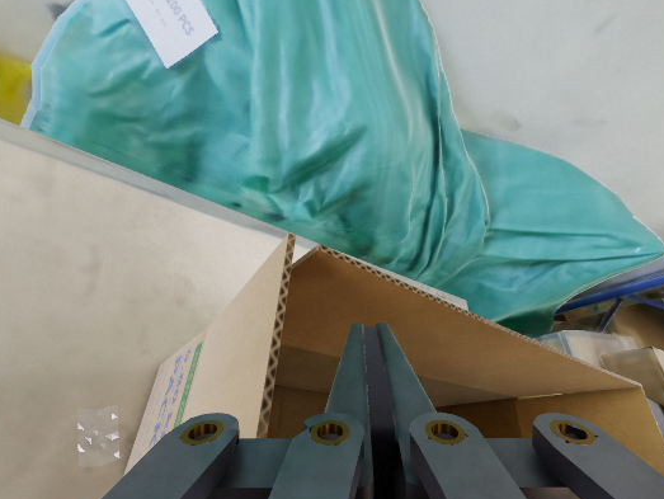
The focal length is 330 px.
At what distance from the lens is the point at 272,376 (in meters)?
0.111

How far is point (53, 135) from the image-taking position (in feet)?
1.776

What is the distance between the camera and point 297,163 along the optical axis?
0.507 m

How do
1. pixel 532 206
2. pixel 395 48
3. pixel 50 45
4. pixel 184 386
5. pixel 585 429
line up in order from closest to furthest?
pixel 585 429 → pixel 184 386 → pixel 50 45 → pixel 395 48 → pixel 532 206

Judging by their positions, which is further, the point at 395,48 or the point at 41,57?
the point at 395,48

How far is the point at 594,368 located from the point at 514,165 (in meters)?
0.855

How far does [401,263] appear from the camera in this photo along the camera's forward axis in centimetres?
87.7

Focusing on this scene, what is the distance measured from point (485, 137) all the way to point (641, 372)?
0.985 m

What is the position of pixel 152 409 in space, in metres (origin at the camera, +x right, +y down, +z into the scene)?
(-0.162, 0.147, 0.313)

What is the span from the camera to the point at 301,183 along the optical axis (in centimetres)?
52.9

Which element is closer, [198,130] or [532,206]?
[198,130]

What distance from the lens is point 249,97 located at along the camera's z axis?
1.501 ft

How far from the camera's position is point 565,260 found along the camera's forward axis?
0.896m

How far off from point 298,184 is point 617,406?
508mm

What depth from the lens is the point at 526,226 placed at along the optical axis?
882mm

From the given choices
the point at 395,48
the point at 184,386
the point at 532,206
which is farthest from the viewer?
the point at 532,206

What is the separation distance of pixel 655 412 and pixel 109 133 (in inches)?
65.44

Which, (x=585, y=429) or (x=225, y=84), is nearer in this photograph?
(x=585, y=429)

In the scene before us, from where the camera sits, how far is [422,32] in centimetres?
67.7

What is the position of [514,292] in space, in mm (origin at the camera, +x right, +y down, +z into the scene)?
(582, 137, 991)

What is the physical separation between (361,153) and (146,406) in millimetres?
431

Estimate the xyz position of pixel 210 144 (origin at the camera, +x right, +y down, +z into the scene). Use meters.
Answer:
(-0.205, -0.180, 0.580)

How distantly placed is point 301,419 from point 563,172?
1051 millimetres
